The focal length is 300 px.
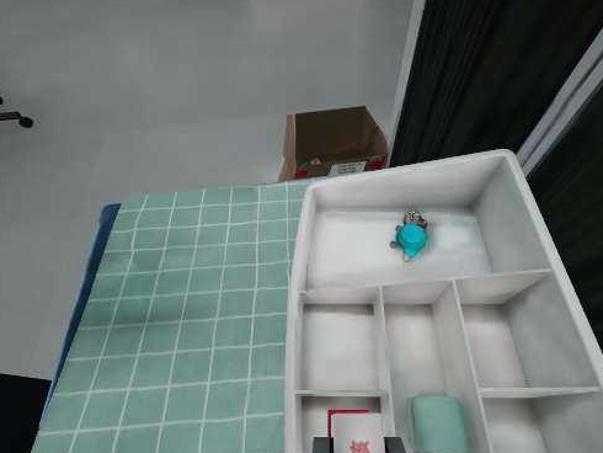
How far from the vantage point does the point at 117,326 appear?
0.417 meters

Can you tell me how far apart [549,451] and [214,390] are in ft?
1.049

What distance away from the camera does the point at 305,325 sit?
20.9 cm

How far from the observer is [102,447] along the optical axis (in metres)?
0.343

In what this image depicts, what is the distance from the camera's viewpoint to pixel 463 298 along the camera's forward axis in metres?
0.196

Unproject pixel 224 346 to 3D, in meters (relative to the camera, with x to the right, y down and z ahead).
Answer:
(-0.094, 0.150, 0.388)

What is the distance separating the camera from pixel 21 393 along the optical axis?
462 millimetres

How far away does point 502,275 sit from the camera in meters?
0.162

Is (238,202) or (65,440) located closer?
(65,440)

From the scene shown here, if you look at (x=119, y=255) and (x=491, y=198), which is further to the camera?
(x=119, y=255)

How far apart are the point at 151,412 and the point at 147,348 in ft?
0.242

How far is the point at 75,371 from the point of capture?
39.2 cm

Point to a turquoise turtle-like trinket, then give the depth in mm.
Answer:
(409, 245), 225 mm

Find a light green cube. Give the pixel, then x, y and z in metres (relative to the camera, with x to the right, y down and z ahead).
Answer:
(441,425), at (0.072, 0.102, 0.149)

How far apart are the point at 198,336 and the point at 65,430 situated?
16.1 cm

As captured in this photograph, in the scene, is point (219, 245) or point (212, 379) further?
point (219, 245)

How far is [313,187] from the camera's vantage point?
243mm

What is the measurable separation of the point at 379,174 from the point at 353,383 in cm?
14.6

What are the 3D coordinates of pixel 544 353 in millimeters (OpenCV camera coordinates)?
(137, 72, 159)
